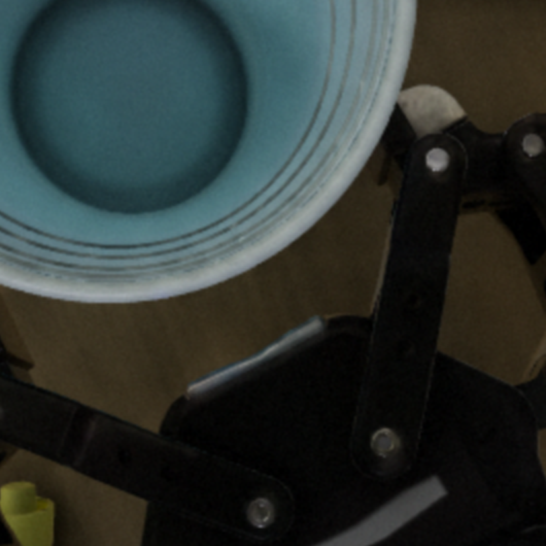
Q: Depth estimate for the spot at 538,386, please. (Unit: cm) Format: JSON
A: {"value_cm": 18.8}
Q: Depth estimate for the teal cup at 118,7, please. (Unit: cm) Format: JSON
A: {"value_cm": 25.8}
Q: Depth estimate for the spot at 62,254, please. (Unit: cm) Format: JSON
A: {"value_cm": 16.1}
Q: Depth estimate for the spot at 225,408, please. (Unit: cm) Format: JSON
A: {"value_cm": 18.2}
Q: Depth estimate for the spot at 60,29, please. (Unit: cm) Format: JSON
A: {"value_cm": 25.7}
